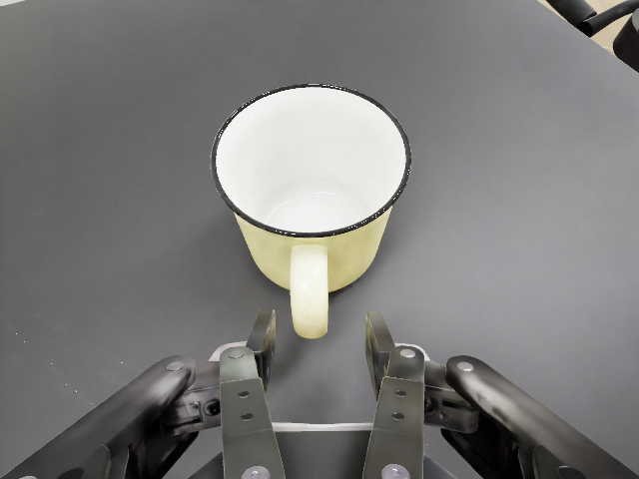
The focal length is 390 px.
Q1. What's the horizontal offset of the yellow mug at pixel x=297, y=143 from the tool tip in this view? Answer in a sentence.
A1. The arm's lateral step to align the jaws with the yellow mug is 1.4 cm left.

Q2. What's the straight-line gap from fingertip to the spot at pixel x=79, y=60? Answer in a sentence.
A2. The straight-line distance between the gripper tips and the spot at pixel x=79, y=60 is 35.0 cm.

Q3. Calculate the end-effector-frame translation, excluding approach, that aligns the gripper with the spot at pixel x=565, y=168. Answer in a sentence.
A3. Getting the TCP in line with the spot at pixel x=565, y=168 takes 18.4 cm right and 6.5 cm up.

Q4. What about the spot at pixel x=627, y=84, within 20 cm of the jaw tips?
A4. no

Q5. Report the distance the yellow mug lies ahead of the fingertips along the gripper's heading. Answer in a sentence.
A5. Along where the gripper points, the separation between its tips and the yellow mug is 8.3 cm.

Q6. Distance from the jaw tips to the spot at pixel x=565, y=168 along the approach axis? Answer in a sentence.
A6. Counting only the direction the gripper points, the spot at pixel x=565, y=168 is ahead of the jaw tips by 13.3 cm.

